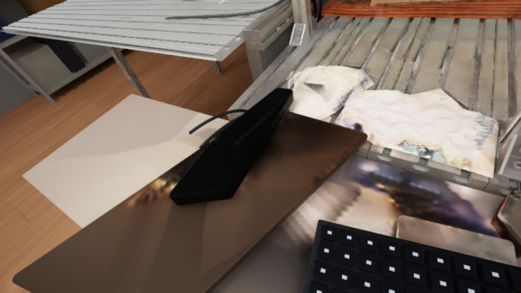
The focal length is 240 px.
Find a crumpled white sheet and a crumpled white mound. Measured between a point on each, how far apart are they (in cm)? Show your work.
Crumpled white sheet: at (429, 121), depth ~ 31.4 cm
Crumpled white mound: at (338, 89), depth ~ 37.6 cm
Offset across the image ~ 11.3 cm
Depth offset = 37.6 - 31.4 = 6.2 cm
Straight-line distance = sqrt(offset across the image**2 + depth offset**2) = sqrt(11.3**2 + 6.2**2) = 12.9 cm
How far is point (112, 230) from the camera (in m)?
0.283
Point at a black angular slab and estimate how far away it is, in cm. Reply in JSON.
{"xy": [244, 145], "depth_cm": 30.7}
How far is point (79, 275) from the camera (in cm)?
25.3
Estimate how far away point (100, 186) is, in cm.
37.7
